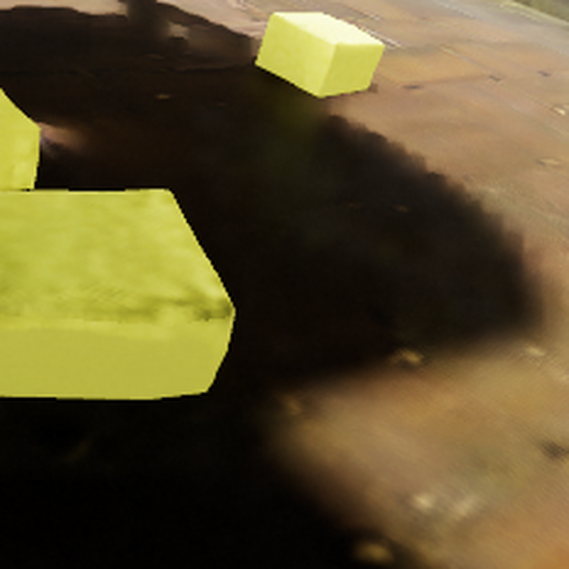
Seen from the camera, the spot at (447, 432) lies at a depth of 15.2 centimeters.
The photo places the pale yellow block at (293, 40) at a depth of 28.9 centimeters.
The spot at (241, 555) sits 11.3 centimeters from the camera.
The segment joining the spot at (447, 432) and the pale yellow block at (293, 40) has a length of 18.5 centimeters.
